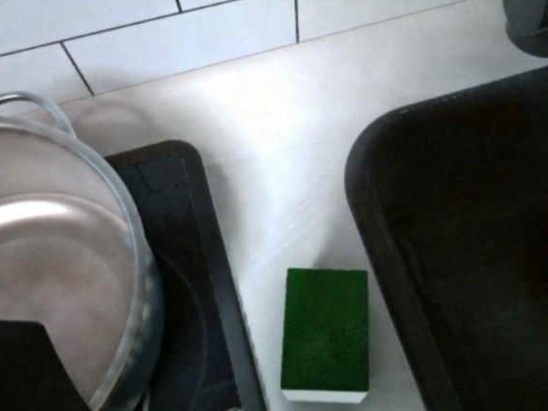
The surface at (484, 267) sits 268 millimeters from the camera.
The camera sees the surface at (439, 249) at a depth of 274 millimeters.
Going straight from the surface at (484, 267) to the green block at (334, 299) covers 133 millimeters.
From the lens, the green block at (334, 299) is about 168 millimeters away.
